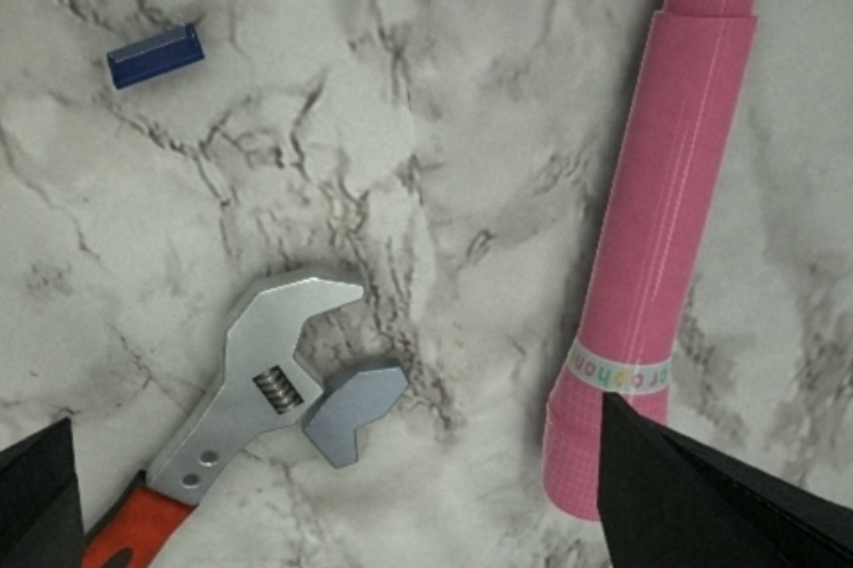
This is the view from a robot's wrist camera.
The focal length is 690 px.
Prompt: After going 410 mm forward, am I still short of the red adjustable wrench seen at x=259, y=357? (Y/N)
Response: N.

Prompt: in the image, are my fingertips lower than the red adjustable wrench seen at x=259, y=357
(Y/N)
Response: Y.

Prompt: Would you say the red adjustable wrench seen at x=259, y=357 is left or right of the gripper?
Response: Left.

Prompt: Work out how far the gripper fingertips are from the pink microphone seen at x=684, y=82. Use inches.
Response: Around 7.7 in.

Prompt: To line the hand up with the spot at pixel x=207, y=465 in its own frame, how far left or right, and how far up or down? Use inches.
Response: Left by 2.1 in; down by 2.6 in.

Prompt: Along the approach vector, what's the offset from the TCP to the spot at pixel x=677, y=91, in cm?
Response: Around 14.6 cm.

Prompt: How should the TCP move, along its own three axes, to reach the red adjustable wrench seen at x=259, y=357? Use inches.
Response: Left by 1.1 in; down by 0.6 in; forward by 6.8 in.

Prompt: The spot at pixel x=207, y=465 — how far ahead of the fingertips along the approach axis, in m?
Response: Around 0.189 m.

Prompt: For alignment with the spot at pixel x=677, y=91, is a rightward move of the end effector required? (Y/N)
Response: Y.

